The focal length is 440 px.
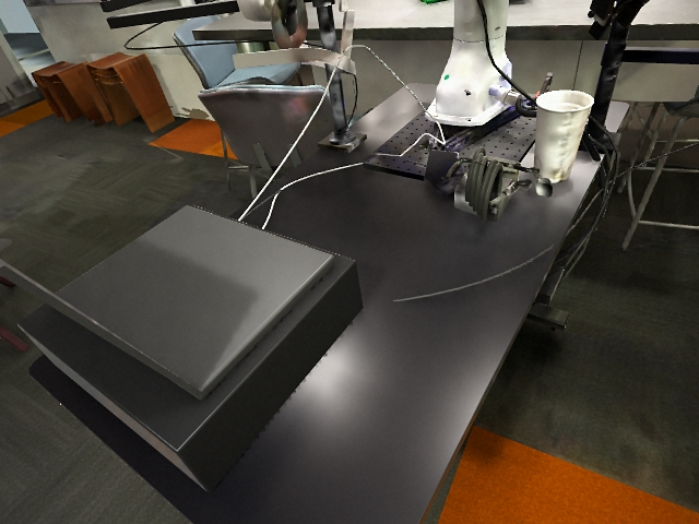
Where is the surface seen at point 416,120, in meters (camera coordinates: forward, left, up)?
(1.099, -0.169, 0.355)

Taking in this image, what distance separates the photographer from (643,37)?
111.6cm

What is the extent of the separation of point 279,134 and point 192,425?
119.8cm

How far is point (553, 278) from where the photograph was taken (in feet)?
2.726

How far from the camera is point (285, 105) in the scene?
1.349 m

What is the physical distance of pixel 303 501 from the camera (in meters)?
0.456

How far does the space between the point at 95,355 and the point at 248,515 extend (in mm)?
259

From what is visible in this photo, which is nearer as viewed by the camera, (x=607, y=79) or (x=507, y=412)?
(x=607, y=79)

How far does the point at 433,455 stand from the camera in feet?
1.554

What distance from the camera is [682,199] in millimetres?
2086

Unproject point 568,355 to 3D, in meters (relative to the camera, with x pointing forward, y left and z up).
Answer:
(1.529, -0.764, -0.326)

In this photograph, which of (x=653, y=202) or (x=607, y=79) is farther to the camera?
(x=653, y=202)

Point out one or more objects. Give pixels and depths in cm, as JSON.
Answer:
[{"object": "dark grey box", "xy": [196, 323], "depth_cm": 51.6}, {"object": "chair", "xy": [632, 228], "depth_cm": 180.2}, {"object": "white cup", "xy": [572, 116], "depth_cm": 73.3}]

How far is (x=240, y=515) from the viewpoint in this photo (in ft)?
1.488

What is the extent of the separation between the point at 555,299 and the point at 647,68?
0.855 m

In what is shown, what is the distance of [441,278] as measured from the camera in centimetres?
67.7

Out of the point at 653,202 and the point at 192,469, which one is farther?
the point at 653,202

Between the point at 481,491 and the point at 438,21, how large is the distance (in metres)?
1.428
